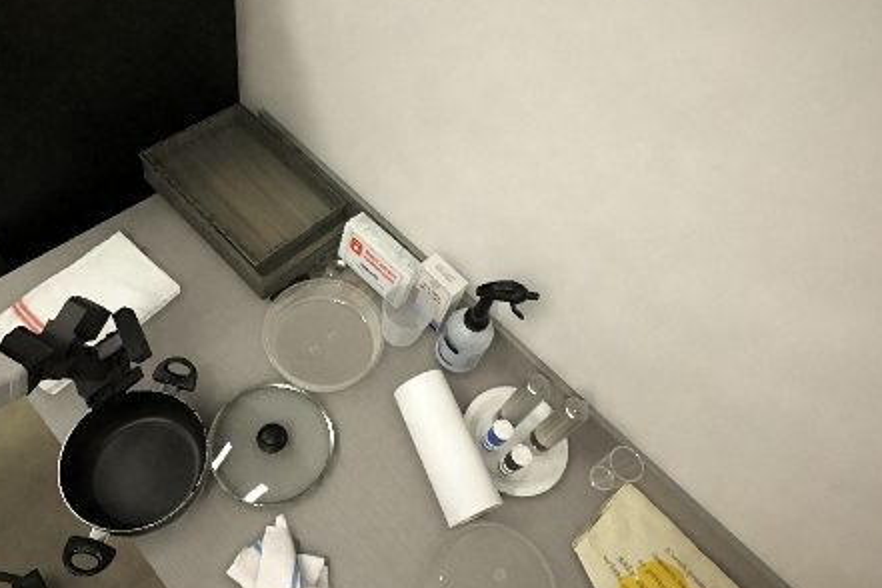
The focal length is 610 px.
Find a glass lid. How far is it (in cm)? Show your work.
Pixel: (251, 433)
Edge pixels: (271, 382), (271, 508)
Size in pixels = 508 - 382 = 126 px
Actual size: about 24.5 cm
Distance from the camera = focal length * actual size / size in pixels = 610 * 24.5 / 126 = 118.6 cm
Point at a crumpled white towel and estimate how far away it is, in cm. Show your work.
Pixel: (257, 573)
Edge pixels: (228, 569), (327, 569)
Size in pixels = 327 - 228 = 99 px
Actual size: about 17.5 cm
Distance from the camera = focal length * actual size / size in pixels = 610 * 17.5 / 99 = 107.8 cm
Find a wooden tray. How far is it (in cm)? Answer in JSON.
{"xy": [229, 189], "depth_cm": 147.2}
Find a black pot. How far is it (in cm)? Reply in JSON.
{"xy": [115, 463], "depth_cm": 115.0}
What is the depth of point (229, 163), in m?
1.51
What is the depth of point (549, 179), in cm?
101.1
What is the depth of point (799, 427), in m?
0.93
